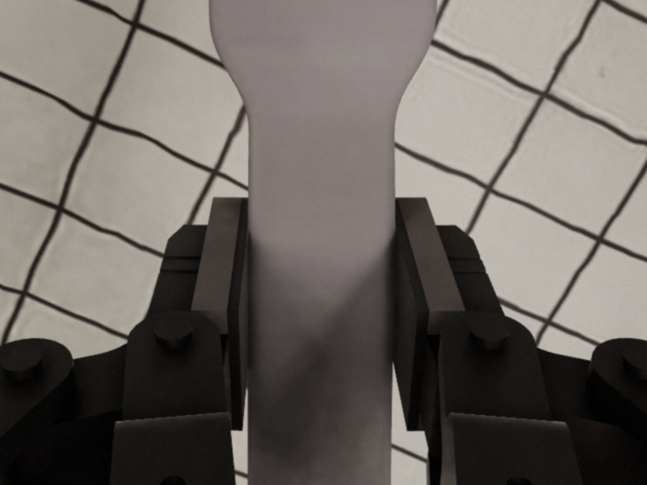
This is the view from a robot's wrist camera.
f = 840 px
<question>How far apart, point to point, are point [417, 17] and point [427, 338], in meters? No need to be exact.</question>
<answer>0.05 meters.</answer>
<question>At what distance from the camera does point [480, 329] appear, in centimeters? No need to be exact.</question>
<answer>11 centimeters.</answer>
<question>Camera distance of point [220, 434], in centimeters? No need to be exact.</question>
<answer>9 centimeters.</answer>
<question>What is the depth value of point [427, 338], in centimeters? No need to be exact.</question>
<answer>12 centimeters.</answer>
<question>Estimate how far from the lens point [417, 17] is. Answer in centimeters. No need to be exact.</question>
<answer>13 centimeters.</answer>
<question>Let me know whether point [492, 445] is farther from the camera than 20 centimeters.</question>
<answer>No.</answer>
